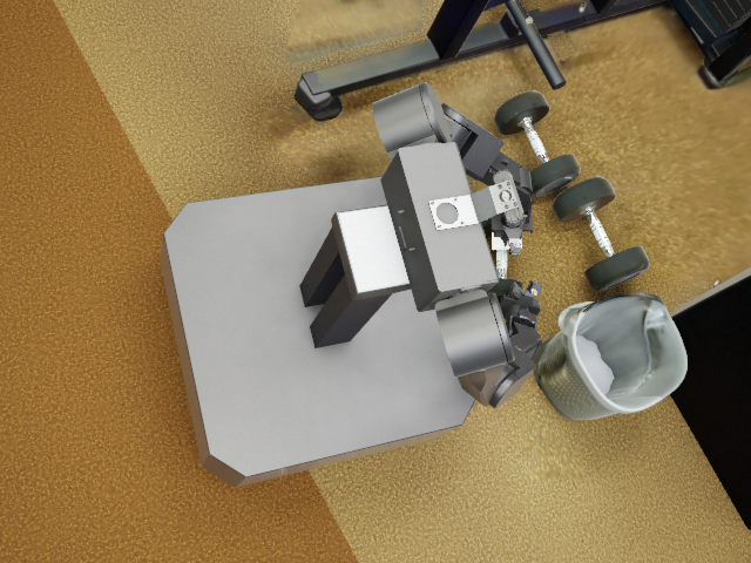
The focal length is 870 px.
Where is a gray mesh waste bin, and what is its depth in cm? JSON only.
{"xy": [641, 339], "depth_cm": 215.5}
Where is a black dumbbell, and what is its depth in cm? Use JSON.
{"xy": [528, 110], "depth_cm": 235.3}
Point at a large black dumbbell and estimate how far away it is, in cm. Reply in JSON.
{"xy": [581, 199], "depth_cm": 229.2}
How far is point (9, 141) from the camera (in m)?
2.10
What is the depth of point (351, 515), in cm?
202.2
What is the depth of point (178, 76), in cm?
227.1
